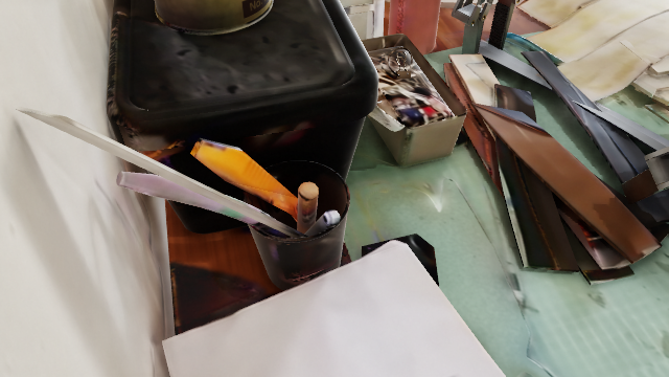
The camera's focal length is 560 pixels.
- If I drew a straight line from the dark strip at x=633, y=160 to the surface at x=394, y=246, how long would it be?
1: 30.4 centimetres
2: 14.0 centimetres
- 1
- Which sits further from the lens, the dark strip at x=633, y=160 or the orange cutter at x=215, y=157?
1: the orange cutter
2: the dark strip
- 2
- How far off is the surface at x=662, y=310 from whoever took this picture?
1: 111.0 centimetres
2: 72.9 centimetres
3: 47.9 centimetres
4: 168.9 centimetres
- 3
